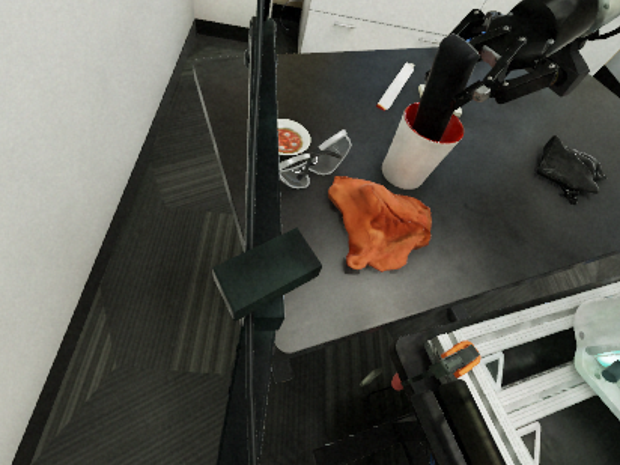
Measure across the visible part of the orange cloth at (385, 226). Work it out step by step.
Physical span ≈ 12.5 cm
Edges: (343, 222), (430, 231)
Span in pixels = sqrt((430 - 343)^2 + (231 - 222)^2) = 87 px
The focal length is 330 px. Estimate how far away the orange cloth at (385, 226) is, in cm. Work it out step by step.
Distance from the camera = focal length * physical span / span in pixels = 330 * 12.5 / 87 = 47.4 cm
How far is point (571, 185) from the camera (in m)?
0.595
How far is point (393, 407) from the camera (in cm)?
115.3
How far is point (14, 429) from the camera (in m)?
0.846
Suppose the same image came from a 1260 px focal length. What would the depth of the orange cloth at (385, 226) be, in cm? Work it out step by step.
Distance from the camera = focal length * physical span / span in pixels = 1260 * 12.5 / 87 = 181.0 cm
